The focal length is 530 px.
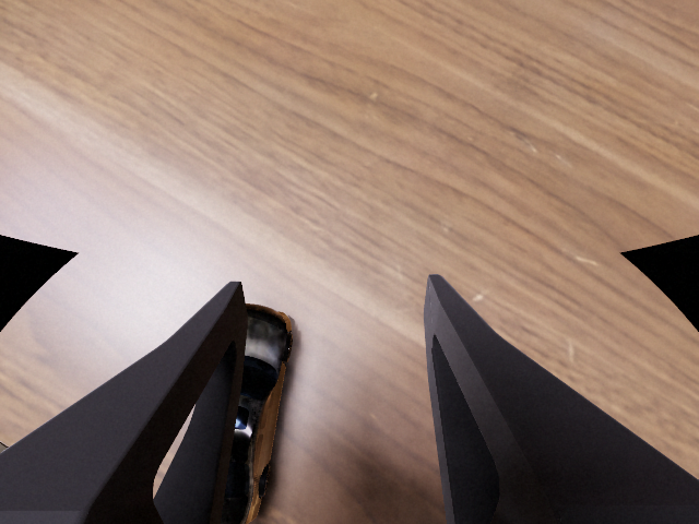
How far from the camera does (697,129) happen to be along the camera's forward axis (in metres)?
0.224

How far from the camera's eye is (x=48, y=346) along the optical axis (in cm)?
19.7

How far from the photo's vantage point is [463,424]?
11.4cm

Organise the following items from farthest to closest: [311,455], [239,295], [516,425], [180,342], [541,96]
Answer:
[541,96] > [311,455] > [239,295] > [180,342] > [516,425]

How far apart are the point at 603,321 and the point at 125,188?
19.5 centimetres

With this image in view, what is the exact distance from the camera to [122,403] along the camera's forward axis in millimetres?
80

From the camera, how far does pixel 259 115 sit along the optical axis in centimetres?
21.8

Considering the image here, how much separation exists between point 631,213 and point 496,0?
0.356ft

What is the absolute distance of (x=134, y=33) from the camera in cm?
22.2

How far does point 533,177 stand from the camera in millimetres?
217

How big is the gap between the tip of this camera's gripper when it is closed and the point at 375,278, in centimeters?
7.5

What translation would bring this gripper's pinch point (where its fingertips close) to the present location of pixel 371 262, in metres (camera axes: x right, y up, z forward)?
(0.013, 0.009, 0.074)

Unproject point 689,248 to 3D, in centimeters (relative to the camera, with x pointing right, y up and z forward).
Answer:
(1.0, 0.0, 1.6)

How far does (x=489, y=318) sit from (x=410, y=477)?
0.066 m

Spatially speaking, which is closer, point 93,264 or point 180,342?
point 180,342

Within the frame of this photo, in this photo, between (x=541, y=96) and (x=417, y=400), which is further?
(x=541, y=96)

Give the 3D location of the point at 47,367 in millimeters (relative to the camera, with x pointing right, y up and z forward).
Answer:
(-111, -39, 196)

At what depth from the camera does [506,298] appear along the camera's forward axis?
0.680 feet

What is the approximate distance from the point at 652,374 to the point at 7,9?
0.985 feet

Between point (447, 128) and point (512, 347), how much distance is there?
14.7cm

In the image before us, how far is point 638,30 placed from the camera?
0.760 ft

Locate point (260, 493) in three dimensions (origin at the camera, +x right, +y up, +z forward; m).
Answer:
(-0.031, -0.080, 0.182)

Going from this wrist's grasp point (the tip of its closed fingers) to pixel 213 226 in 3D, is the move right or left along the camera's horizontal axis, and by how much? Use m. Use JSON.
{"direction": "left", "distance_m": 0.050}

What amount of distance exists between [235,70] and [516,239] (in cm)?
13.4

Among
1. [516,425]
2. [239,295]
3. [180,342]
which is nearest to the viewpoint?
[516,425]

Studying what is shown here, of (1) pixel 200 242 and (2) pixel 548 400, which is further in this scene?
(1) pixel 200 242

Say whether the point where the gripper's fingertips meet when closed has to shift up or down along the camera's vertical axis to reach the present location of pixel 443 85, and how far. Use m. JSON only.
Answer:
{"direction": "up", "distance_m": 0.083}
